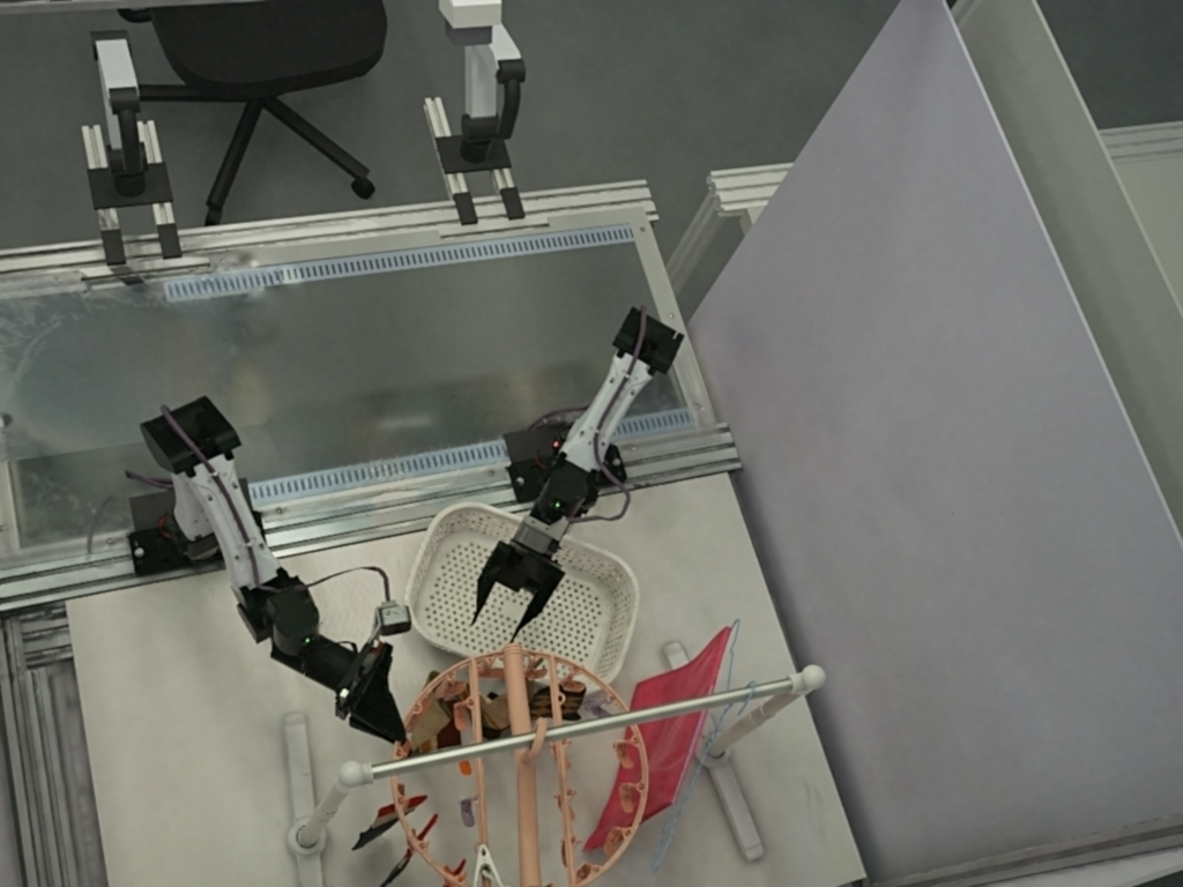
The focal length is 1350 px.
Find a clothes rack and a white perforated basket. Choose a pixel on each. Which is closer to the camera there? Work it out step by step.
Clothes rack: pixel (299, 839), depth ~ 194.1 cm
White perforated basket: pixel (439, 549), depth ~ 218.7 cm
Compare the depths: 194.1 < 218.7
Closer: clothes rack
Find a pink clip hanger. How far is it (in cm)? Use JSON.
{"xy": [519, 702], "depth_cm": 174.1}
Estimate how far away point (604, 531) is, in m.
2.279
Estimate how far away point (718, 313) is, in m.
2.400
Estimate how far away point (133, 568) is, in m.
2.057
